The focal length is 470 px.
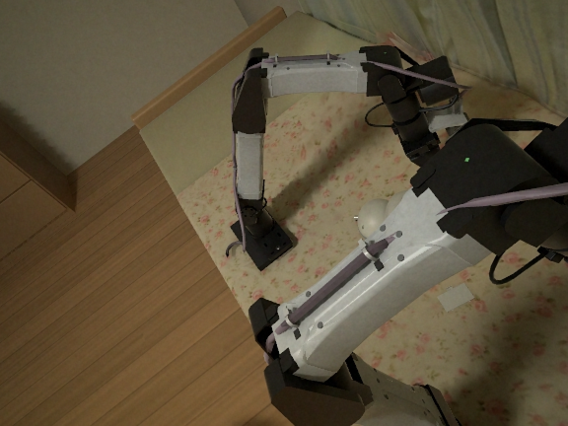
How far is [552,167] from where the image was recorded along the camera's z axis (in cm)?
34.3

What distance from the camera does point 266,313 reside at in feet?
1.380

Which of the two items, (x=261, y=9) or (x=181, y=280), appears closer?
(x=181, y=280)

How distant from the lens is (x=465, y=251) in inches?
13.12

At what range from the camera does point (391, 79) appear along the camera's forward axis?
2.573ft

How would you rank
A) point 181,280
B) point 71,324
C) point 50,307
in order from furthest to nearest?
point 50,307
point 71,324
point 181,280

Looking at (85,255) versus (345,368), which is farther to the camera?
(85,255)

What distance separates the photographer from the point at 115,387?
1.746m

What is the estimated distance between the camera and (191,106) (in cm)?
171.1

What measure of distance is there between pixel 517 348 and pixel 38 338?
202.0 centimetres

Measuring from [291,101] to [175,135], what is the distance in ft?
1.467

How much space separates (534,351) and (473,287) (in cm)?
14.8

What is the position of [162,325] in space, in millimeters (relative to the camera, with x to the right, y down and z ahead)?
(-473, 439, 1833)

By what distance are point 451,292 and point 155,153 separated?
3.667ft

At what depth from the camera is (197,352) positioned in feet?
5.514

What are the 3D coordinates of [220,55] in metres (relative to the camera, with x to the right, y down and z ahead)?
(-0.239, -0.592, 1.777)

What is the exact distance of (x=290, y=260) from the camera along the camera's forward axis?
3.590 ft

